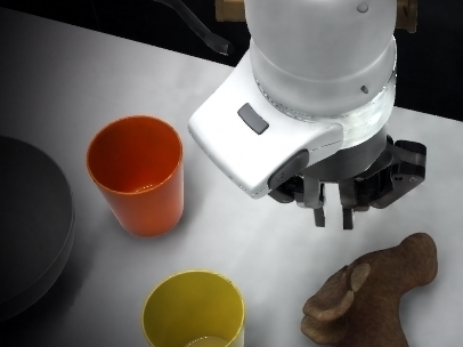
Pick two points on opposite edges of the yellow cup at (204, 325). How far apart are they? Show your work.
Actual size ≈ 7.6 cm
Edges: (141, 325), (243, 325)
Size in the image = 243 − 141 = 102 px
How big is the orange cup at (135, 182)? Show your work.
Actual size ≈ 10.0 cm
Edges: (135, 115), (135, 235)
Size in the image = 235 − 115 = 120 px
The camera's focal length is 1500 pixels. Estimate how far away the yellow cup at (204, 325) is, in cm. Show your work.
Distance from the camera = focal length × actual size ÷ size in the image = 1500 × 7.6 ÷ 102 = 111.8 cm
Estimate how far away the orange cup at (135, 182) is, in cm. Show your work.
Distance from the camera = focal length × actual size ÷ size in the image = 1500 × 10.0 ÷ 120 = 125.0 cm
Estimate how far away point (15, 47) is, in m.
1.375
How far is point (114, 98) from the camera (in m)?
1.336
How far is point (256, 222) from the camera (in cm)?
125.5
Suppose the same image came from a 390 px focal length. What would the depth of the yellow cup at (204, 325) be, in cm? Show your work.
Distance from the camera = focal length × actual size ÷ size in the image = 390 × 7.6 ÷ 102 = 29.1 cm
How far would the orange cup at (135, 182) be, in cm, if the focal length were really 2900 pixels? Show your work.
Distance from the camera = focal length × actual size ÷ size in the image = 2900 × 10.0 ÷ 120 = 241.7 cm
